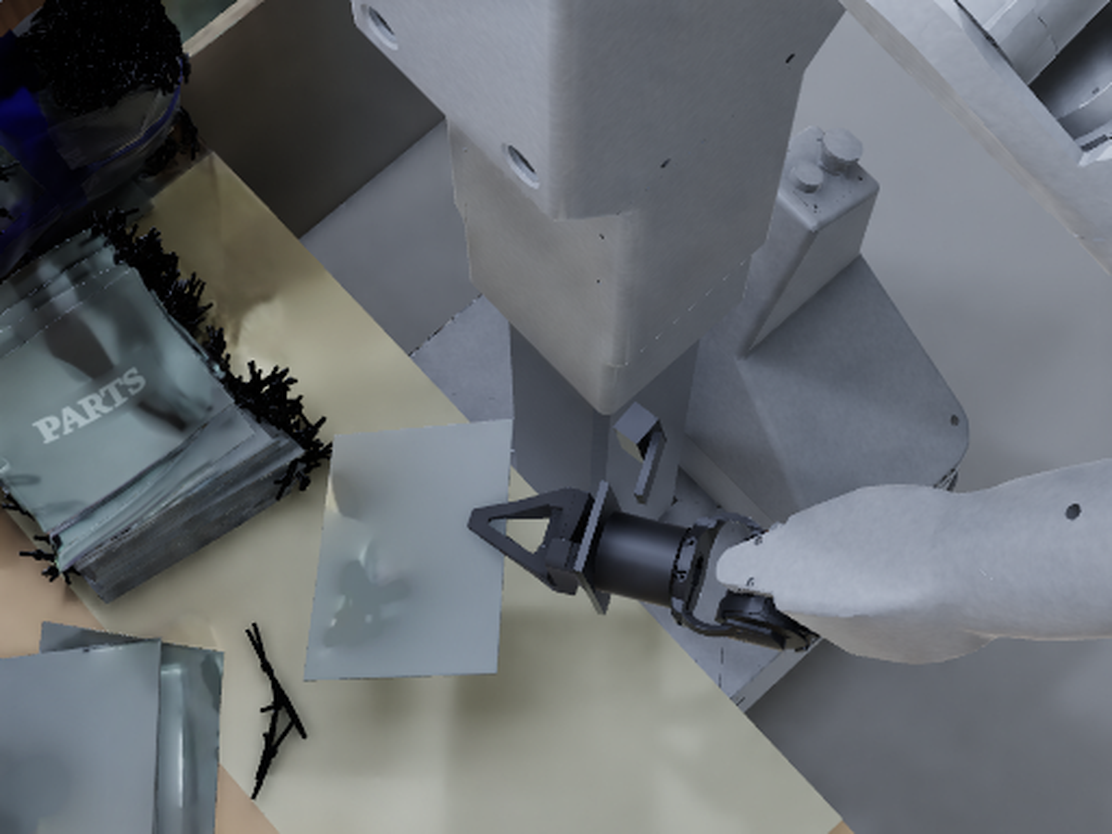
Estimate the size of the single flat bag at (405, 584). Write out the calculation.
Physical size ≈ 18.3 cm
Opposite edges: (400, 677), (416, 428)
Apparent size = √((416 − 400)² + (677 − 428)²) = 250 px
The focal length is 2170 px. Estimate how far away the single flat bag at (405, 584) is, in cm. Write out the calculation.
Depth = focal length × physical size / apparent size = 2170 × 18.3 / 250 = 158.8 cm
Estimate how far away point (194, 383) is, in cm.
164.0
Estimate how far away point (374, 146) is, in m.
2.583
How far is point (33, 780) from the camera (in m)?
1.648
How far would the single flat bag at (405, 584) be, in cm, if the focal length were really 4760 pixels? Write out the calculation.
Depth = focal length × physical size / apparent size = 4760 × 18.3 / 250 = 348.4 cm
